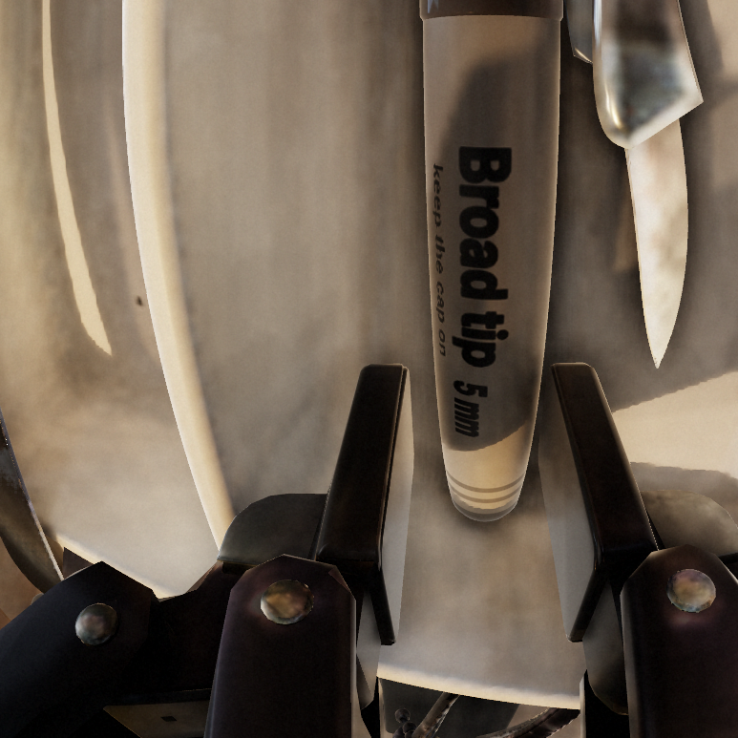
Between the marker pen at (x=476, y=168) and point (x=83, y=322), the one that comes first in depth is the marker pen at (x=476, y=168).
The Euclidean distance from the marker pen at (x=476, y=168) to point (x=120, y=335) measures 100 mm.
Comparing how far point (x=406, y=593) and point (x=719, y=133) are from the camera, the farther is point (x=406, y=593).
The range from the camera to point (x=663, y=666) is 34 mm.
